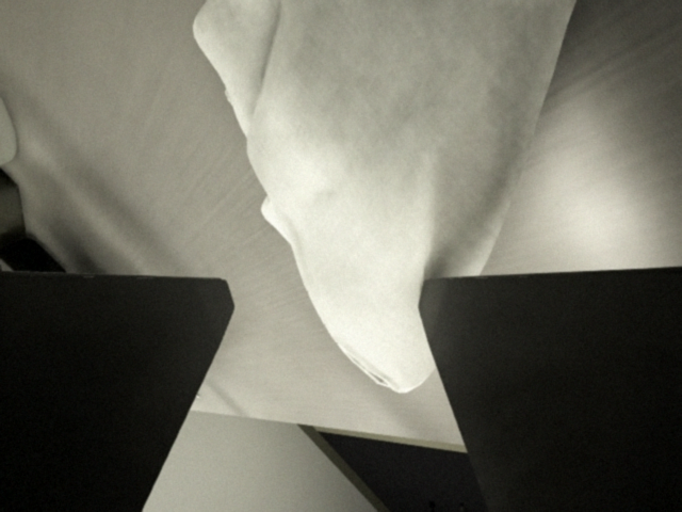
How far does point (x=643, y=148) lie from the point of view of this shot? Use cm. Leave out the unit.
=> 9.6
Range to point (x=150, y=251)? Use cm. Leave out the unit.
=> 31.3
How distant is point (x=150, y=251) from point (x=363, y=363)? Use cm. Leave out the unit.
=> 30.3
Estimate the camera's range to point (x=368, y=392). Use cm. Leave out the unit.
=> 26.3
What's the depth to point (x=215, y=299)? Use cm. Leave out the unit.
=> 7.4
